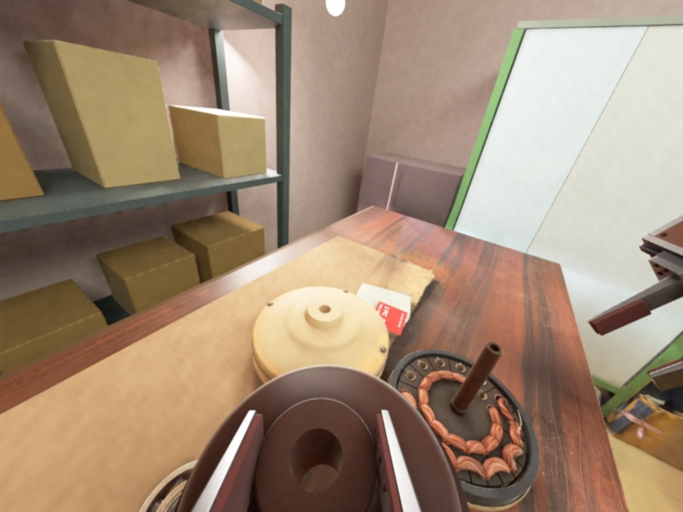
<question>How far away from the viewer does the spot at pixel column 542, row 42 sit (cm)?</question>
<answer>83.7 centimeters</answer>
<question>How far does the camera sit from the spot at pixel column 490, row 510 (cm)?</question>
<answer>21.5 centimeters</answer>
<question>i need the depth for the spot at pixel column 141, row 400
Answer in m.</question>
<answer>0.276 meters</answer>
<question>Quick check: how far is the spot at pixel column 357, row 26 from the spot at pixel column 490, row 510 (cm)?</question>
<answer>181.0 centimeters</answer>
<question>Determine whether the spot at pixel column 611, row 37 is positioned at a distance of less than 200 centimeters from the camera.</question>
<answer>Yep</answer>
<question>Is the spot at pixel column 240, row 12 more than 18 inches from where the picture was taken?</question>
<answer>Yep</answer>
